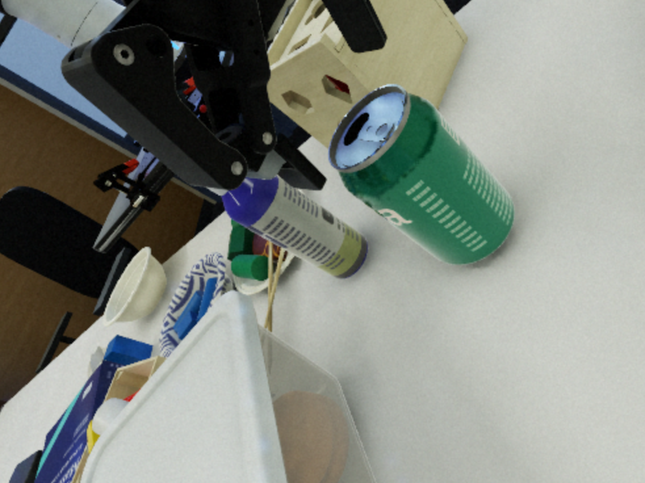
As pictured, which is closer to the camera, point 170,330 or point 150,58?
point 150,58

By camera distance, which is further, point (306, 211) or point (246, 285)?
point (246, 285)

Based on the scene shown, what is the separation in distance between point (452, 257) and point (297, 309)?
0.184 m

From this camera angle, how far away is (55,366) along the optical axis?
43.81 inches

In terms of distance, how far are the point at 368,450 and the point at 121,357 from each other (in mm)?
474

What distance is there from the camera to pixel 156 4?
0.349 ft

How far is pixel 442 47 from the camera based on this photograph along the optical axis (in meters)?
0.349

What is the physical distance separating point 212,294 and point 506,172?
36.6 cm

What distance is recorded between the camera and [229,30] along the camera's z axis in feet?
0.398

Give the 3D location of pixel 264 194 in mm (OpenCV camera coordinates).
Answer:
(-42, -35, 269)

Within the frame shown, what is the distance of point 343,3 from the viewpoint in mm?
180

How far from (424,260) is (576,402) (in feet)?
0.425

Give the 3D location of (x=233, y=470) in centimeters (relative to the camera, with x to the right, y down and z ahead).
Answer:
(-4.0, 10.3, 17.1)

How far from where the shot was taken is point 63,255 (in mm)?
1590

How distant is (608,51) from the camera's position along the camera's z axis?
0.813ft

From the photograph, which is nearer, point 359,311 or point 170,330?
point 359,311

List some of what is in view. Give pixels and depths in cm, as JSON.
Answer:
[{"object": "cream bowl", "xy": [137, 303], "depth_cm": 65.2}, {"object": "green soda can", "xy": [405, 130], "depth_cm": 17.7}]

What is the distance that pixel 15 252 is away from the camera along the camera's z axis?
1593 millimetres
